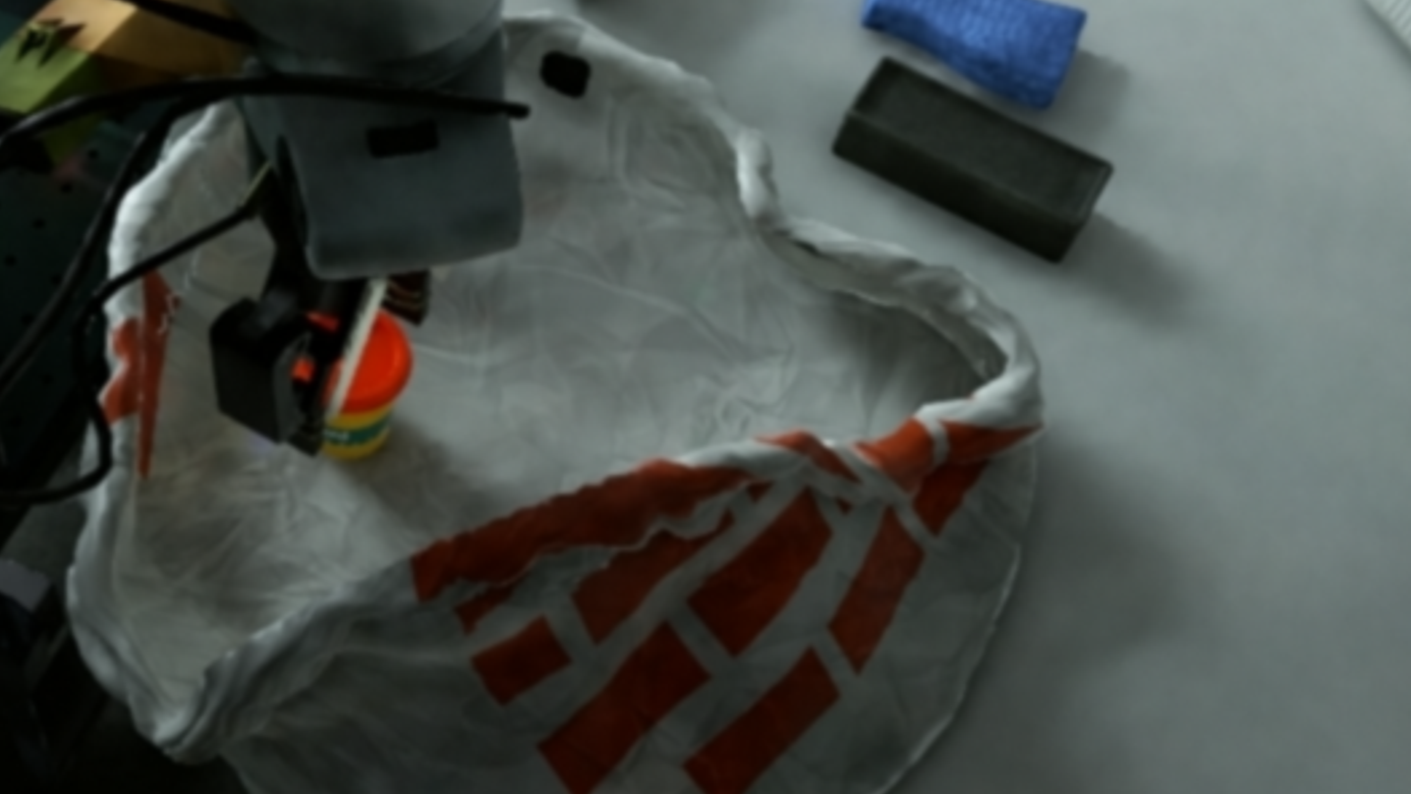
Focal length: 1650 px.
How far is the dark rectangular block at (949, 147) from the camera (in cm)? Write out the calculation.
Physical span ≈ 12.5 cm
Endpoints: (853, 99), (1088, 217)
Span in the image = sqrt((1088 - 853)^2 + (217 - 99)^2) = 263 px
Distance = focal length * physical span / span in the image = 1650 * 12.5 / 263 = 78.4 cm
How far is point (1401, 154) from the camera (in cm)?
86.8
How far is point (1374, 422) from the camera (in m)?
0.768
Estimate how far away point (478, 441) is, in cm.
71.7
